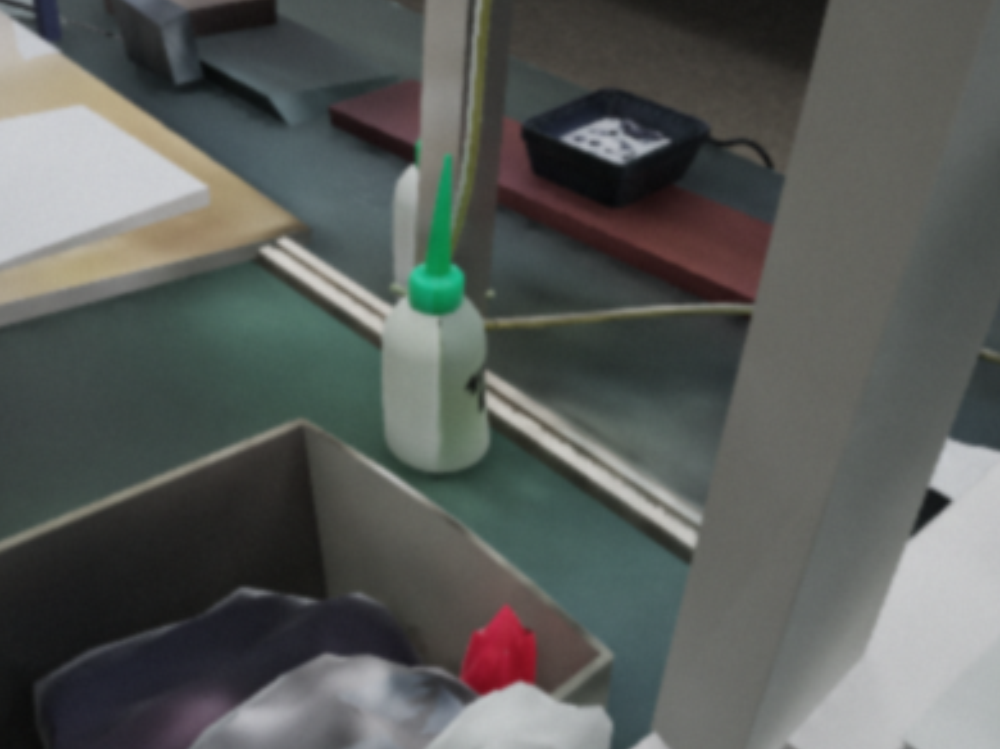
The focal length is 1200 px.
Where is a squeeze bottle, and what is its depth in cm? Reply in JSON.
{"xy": [447, 427], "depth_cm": 65.5}
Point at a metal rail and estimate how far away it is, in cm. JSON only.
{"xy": [585, 455], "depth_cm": 69.2}
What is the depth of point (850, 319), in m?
0.237
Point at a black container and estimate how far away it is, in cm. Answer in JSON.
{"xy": [639, 152], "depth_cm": 92.5}
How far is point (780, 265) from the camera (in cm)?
24.9
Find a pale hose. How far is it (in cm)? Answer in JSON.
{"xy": [667, 311], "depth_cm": 78.7}
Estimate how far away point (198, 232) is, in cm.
85.0
